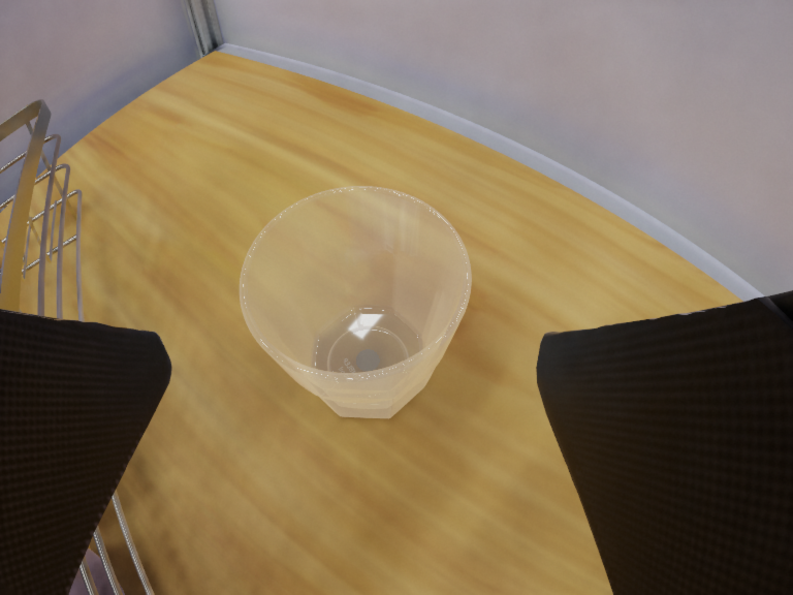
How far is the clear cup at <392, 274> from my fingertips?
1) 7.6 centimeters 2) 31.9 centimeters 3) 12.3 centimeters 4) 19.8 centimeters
3) 12.3 centimeters
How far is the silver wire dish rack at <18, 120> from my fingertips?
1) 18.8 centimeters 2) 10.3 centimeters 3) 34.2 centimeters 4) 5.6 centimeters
3) 34.2 centimeters
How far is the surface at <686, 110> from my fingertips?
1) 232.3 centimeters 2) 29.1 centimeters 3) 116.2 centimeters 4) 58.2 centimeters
2) 29.1 centimeters
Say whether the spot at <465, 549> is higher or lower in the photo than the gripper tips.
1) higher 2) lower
2) lower
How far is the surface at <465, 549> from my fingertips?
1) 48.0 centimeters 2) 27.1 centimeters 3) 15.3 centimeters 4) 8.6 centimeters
3) 15.3 centimeters
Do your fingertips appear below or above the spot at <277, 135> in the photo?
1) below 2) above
1) below
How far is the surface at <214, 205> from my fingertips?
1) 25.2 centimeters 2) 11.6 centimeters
1) 25.2 centimeters
